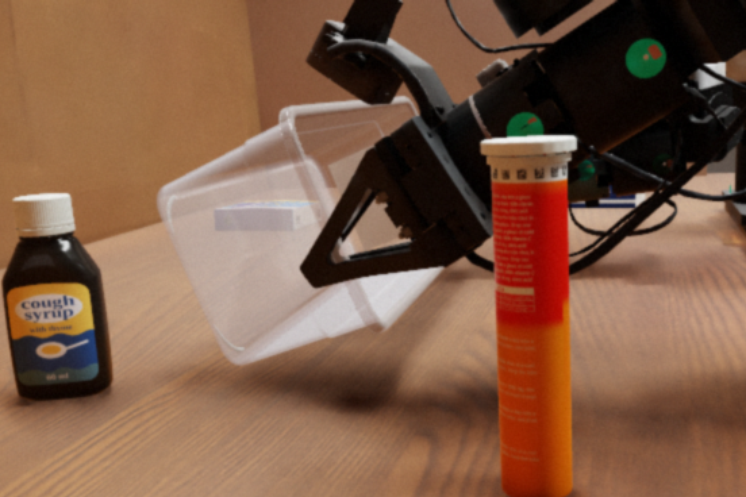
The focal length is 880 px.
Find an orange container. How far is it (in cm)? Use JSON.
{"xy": [541, 304], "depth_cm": 31.7}
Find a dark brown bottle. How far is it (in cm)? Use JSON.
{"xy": [43, 304], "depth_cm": 47.1}
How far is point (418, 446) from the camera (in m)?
0.39
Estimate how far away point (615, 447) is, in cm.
38.0
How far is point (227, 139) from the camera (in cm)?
144.9
